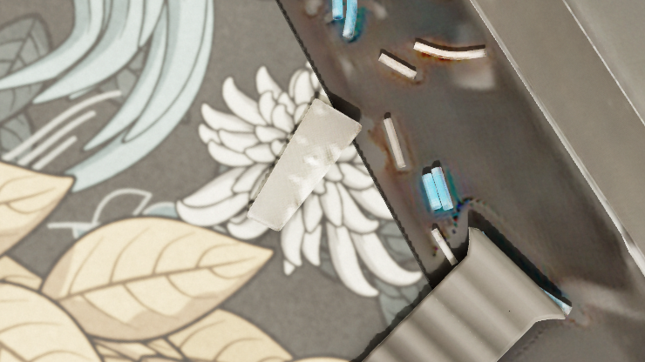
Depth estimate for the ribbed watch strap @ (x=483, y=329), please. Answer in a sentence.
The distance from the camera to the ribbed watch strap @ (x=483, y=329) is 0.647 m.
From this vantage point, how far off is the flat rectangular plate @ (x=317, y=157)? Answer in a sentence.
The flat rectangular plate @ (x=317, y=157) is at a depth of 0.654 m.
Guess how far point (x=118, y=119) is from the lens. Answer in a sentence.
The estimated depth of point (x=118, y=119) from the camera is 0.656 m.
